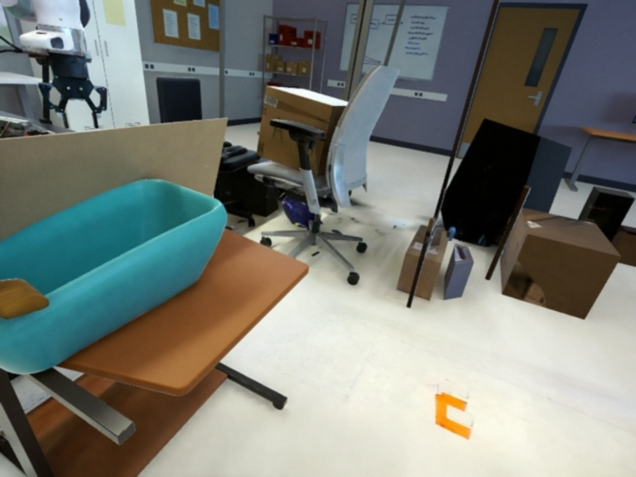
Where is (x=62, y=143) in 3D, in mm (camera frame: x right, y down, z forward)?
(-427, -159, 549)

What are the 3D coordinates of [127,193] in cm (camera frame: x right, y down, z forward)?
(-41.0, -9.7, 70.5)

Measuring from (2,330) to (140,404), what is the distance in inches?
30.45

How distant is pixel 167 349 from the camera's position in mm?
539

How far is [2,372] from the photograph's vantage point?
63.8cm

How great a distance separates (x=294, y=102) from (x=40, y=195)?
119.0cm

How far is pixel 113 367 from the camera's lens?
1.635 feet

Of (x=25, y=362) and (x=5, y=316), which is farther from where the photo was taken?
(x=25, y=362)

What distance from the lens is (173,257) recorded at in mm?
575

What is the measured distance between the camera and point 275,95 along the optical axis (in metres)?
1.57

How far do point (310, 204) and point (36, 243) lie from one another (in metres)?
1.13

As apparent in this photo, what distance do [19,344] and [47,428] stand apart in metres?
0.77

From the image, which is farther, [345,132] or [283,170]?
[283,170]

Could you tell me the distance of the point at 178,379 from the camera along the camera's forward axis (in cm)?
49.0

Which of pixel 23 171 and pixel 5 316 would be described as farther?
pixel 23 171

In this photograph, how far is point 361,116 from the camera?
1438 mm

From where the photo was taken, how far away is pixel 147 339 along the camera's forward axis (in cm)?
55.2

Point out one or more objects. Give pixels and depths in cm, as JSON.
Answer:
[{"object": "grey chair", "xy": [373, 96], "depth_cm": 140.5}, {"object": "teal tub", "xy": [52, 294], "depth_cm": 43.5}]
